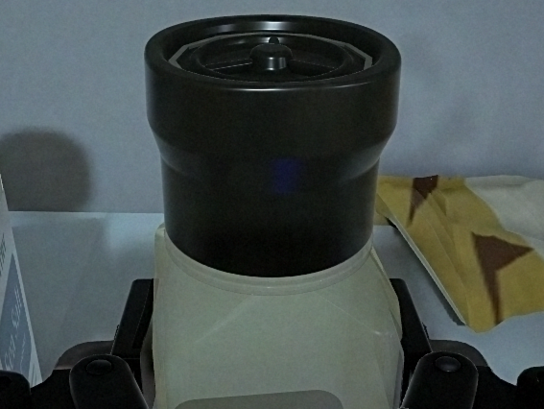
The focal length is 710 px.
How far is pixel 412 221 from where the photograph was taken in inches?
14.89

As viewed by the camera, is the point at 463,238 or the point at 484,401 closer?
the point at 484,401

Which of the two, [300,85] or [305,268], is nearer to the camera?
[300,85]

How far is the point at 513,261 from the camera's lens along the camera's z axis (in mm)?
343

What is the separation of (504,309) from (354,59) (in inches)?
8.03

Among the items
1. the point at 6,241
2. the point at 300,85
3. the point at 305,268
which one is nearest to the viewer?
the point at 300,85

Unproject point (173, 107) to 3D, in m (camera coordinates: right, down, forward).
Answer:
(-0.018, -0.018, 0.130)

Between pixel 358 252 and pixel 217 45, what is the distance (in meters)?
0.05

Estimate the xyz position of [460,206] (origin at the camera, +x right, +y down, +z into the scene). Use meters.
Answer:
(0.101, 0.001, 0.383)

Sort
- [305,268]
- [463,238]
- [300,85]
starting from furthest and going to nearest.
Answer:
[463,238], [305,268], [300,85]

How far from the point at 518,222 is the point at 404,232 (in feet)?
0.19

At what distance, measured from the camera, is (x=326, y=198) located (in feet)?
0.45

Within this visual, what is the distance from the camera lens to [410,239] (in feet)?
1.24

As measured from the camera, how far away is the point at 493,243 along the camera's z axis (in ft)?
1.16

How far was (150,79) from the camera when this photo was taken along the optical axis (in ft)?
0.44

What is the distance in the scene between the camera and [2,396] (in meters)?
0.13

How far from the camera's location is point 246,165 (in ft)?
0.43

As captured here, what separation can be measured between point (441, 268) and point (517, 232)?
2.27 inches

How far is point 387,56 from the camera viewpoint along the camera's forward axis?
0.457 ft

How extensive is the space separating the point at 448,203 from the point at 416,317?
22.9 cm

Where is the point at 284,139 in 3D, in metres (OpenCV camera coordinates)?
(0.002, -0.012, 0.127)

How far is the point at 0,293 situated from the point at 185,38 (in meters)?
0.11

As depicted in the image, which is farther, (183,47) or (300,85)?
(183,47)
